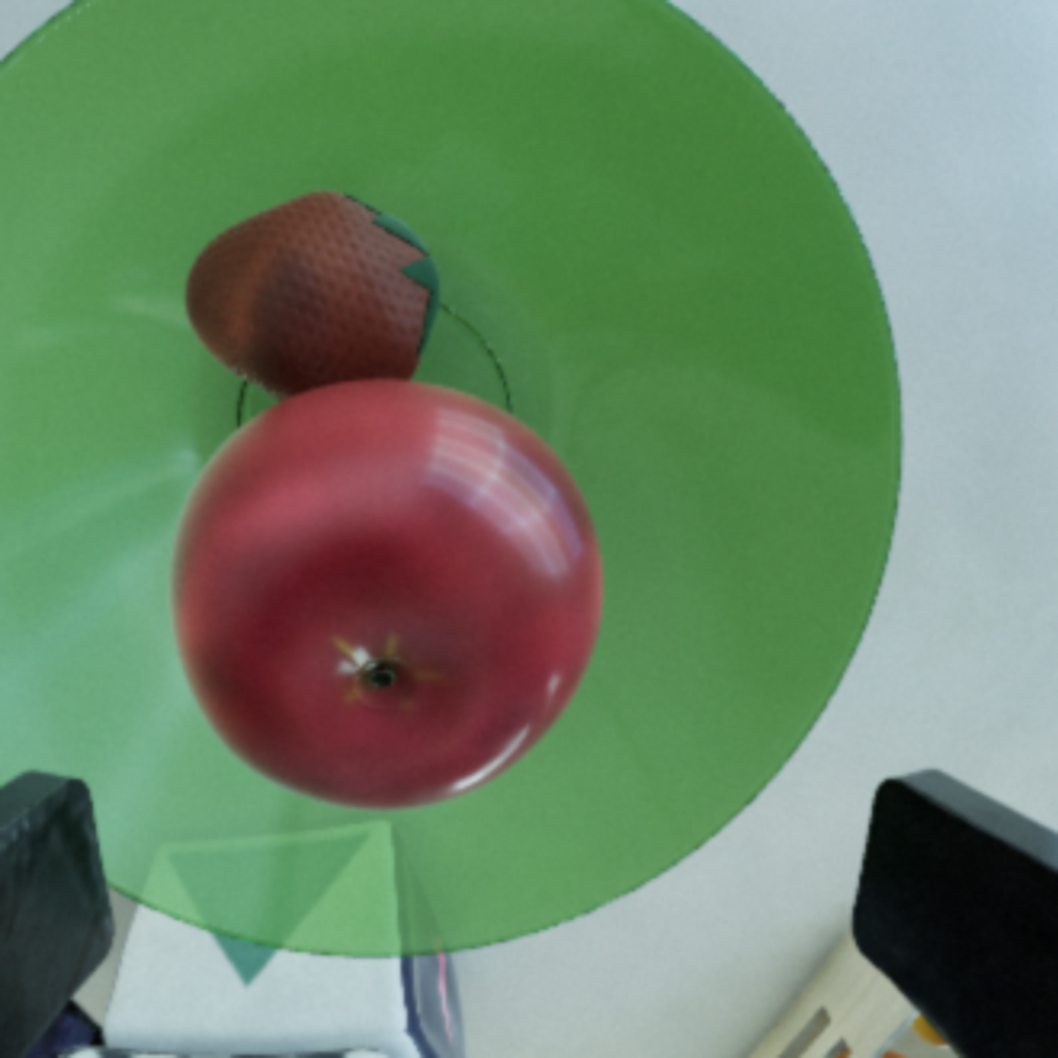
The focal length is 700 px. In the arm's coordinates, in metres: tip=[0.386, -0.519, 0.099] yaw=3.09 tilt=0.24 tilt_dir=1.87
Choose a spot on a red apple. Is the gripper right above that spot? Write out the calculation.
Red apple: at (424, 591)
Spot straight below the gripper: (458, 718)
Gap right in the picture: about -0.005 m
Gap up in the picture: about 0.022 m
Picture right, in the arm's axes = (cos(yaw), sin(yaw)) = (cos(3.09), sin(3.09)) = (-0.999, 0.052)
Picture up, in the arm's axes = (-sin(yaw), cos(yaw)) = (-0.052, -0.999)
Move = gap right * picture right + gap up * picture up = -0.005 * (-0.999, 0.052) + 0.022 * (-0.052, -0.999) = (0.004, -0.022) m
Goal = tip + move = (0.386, -0.519) + (0.004, -0.022) = (0.390, -0.541) m
Distance to move = sqrt(0.004^2 + (-0.022)^2) = 0.022 m
Lined up (within 0.02 m)? 0.022 >= 0.02, so no
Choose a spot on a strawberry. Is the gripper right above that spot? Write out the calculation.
Strawberry: at (376, 296)
Spot straight below the gripper: (458, 718)
Gap right in the picture: about -0.011 m
Gap up in the picture: about 0.061 m
Picture right, in the arm's axes = (cos(yaw), sin(yaw)) = (cos(3.09), sin(3.09)) = (-0.999, 0.052)
Picture up, in the arm's axes = (-sin(yaw), cos(yaw)) = (-0.052, -0.999)
Move = gap right * picture right + gap up * picture up = -0.011 * (-0.999, 0.052) + 0.061 * (-0.052, -0.999) = (0.008, -0.062) m
Goal = tip + move = (0.386, -0.519) + (0.008, -0.062) = (0.394, -0.581) m
Distance to move = sqrt(0.008^2 + (-0.062)^2) = 0.063 m
Lined up (within 0.02 m)? 0.063 >= 0.02, so no
